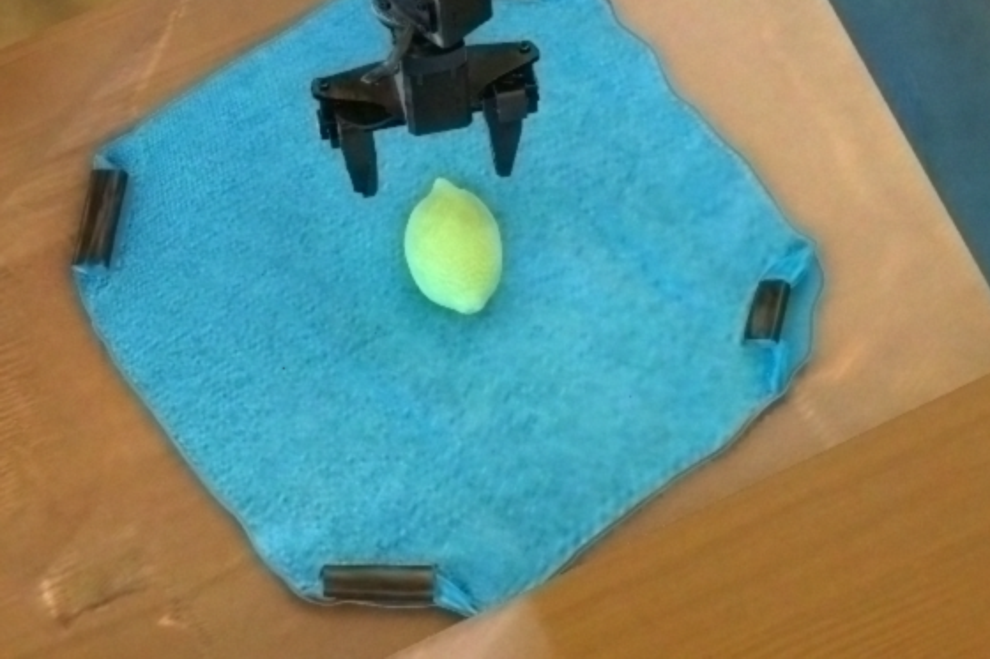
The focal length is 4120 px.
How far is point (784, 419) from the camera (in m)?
1.87
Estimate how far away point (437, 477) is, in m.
1.85
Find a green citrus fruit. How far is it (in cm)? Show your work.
Location: (439, 255)
Edge pixels: (427, 298), (480, 200)
Size in the image = sqrt((480 - 427)**2 + (298 - 200)**2) = 111 px
Actual size ~ 5.1 cm
Depth = focal length * actual size / size in the image = 4120 * 5.1 / 111 = 189.3 cm
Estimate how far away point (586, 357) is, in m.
1.88
